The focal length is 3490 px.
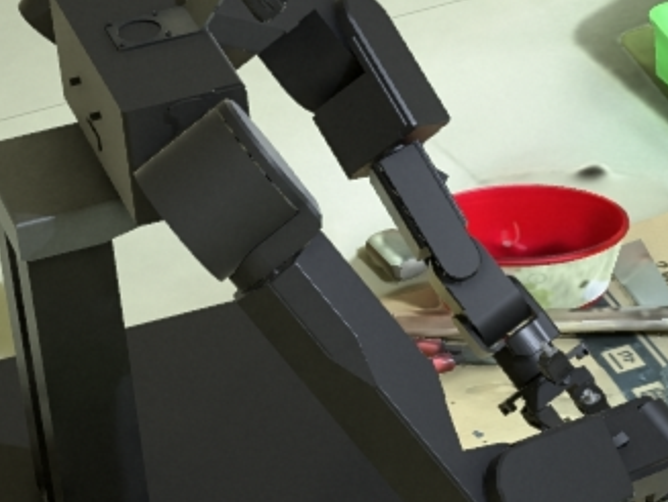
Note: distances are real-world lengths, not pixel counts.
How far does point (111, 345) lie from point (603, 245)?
92.1cm

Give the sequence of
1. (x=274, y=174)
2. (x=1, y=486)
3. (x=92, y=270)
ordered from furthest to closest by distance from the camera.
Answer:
(x=1, y=486), (x=92, y=270), (x=274, y=174)

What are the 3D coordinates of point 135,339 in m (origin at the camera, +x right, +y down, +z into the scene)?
(-0.204, 0.092, 3.597)

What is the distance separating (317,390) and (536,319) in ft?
1.860

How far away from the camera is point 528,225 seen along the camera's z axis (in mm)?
4072

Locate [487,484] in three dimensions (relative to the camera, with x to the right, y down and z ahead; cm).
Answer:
(13.1, 20.0, 299.0)

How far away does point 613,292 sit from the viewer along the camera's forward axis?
13.180 feet

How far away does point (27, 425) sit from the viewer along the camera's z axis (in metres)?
3.355

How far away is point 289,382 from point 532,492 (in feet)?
1.819

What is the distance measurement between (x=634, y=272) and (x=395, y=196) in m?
0.596

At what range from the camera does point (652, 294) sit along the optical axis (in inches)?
157.53

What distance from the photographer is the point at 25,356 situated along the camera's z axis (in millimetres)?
3259

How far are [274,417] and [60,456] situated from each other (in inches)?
12.36

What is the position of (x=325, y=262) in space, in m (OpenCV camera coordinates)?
(-0.007, 0.010, 2.968)

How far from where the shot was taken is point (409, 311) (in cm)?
397.6

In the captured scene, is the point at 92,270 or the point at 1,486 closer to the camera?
the point at 92,270

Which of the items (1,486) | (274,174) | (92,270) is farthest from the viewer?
(1,486)

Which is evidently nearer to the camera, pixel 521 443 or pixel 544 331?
pixel 521 443

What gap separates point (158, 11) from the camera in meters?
3.136

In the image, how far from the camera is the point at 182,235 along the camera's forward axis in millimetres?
2918

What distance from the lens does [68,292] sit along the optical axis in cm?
312.7

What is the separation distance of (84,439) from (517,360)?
20.14 inches

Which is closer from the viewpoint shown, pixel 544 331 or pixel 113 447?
pixel 113 447
